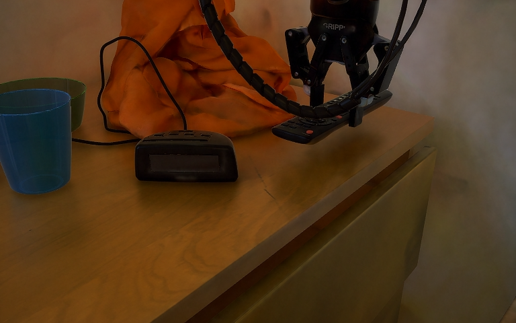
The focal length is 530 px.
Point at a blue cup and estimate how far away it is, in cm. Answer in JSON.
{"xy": [31, 142], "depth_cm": 46.5}
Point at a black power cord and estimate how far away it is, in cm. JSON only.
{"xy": [126, 131], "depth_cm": 64.3}
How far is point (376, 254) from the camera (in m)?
0.65
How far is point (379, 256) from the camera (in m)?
0.66
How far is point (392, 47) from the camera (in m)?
0.41
